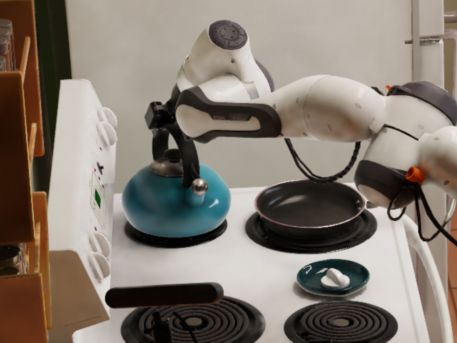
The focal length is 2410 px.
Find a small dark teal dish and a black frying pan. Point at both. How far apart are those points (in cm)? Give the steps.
Small dark teal dish: at (357, 274), depth ≈ 430.2 cm
Black frying pan: at (318, 217), depth ≈ 452.7 cm
Difference across the image ≈ 10.6 cm
Depth difference = 452.7 − 430.2 = 22.5 cm
Total distance = √(difference across the image² + depth difference²) = √(10.6² + 22.5²) = 24.9 cm
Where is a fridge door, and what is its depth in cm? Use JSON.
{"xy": [432, 65], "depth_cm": 484.3}
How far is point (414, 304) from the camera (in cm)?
418.8
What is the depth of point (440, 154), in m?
3.838
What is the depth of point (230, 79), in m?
4.200
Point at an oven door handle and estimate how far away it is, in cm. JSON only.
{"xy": [434, 277], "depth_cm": 443.5}
